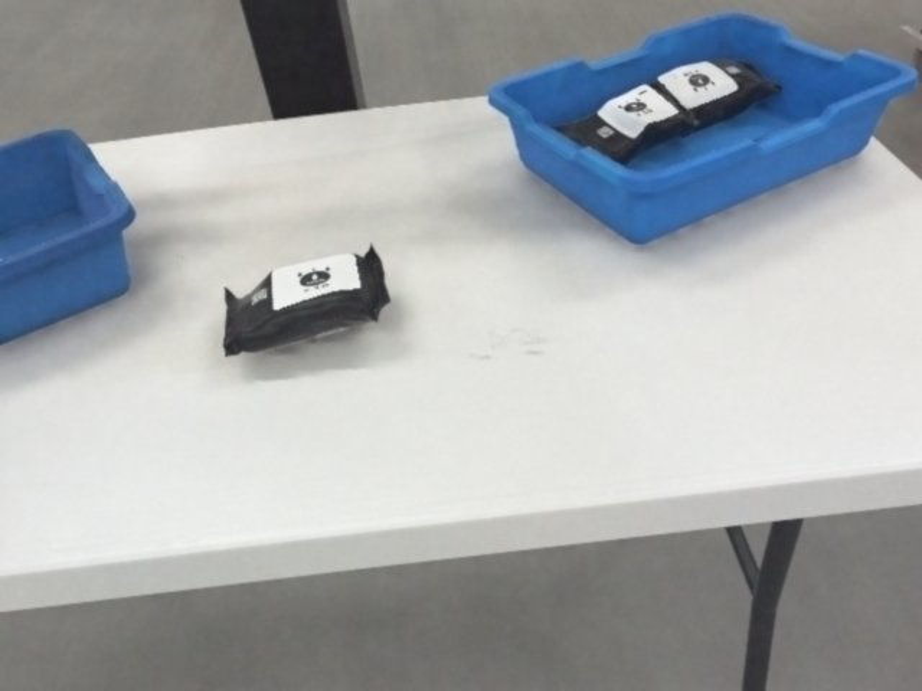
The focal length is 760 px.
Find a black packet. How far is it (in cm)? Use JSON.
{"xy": [310, 285], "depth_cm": 56.0}
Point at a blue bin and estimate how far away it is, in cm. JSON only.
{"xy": [716, 170], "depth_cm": 60.5}
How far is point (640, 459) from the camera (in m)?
0.465
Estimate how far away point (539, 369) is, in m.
0.534
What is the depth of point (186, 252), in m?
0.696
